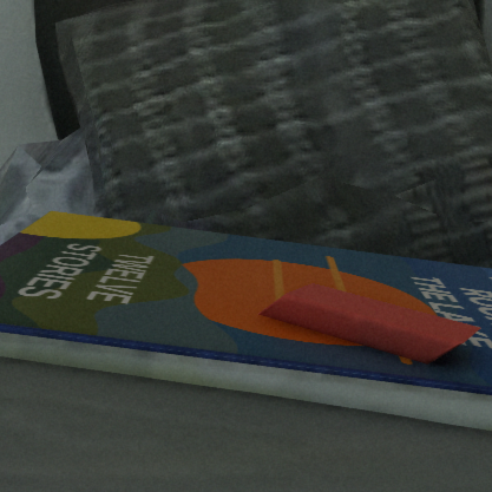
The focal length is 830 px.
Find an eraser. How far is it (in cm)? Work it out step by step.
Position in the image: (363, 316)
Edge pixels: (278, 299), (457, 346)
Apparent size = sqrt((457 - 278)^2 + (346 - 299)^2) = 185 px
Physical size: about 5.9 cm
Distance = focal length * physical size / apparent size = 830 * 5.9 / 185 = 26.5 cm
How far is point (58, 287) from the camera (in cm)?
27.4
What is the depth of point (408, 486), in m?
0.212
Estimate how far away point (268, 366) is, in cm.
23.4
